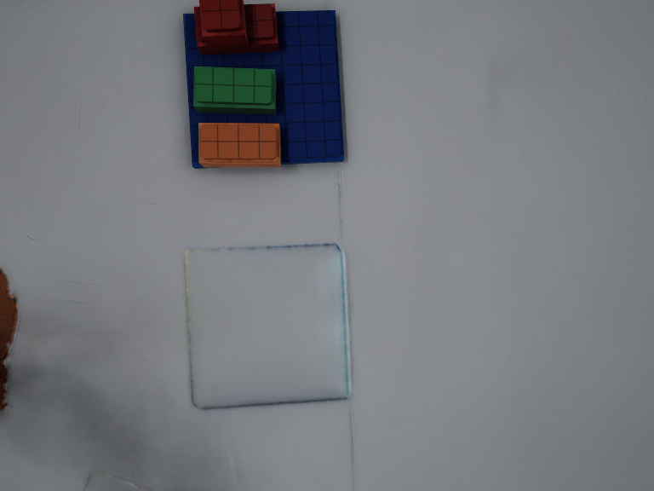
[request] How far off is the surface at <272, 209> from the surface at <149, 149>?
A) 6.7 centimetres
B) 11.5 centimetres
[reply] B)
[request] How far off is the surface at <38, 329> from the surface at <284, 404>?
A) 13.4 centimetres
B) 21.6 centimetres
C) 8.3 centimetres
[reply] B)
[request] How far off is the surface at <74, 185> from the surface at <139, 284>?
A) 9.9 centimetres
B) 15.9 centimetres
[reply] A)
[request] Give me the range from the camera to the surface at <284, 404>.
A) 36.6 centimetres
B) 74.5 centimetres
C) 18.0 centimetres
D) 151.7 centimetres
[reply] A)
